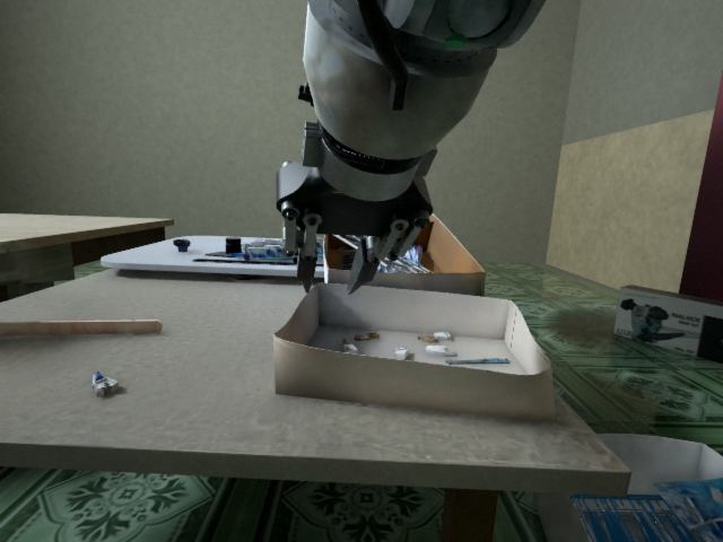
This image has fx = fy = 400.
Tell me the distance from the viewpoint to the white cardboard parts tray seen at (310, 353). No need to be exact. 29 centimeters
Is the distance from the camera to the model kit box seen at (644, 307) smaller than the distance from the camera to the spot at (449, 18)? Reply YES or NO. NO
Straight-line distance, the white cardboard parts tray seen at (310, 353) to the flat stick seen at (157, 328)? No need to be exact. 23 centimeters
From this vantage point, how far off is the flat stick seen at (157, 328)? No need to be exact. 43 centimeters
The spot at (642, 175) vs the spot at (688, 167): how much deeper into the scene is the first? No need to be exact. 25 centimeters
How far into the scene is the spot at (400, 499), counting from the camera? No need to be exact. 54 centimeters
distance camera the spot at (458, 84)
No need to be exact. 14 centimeters
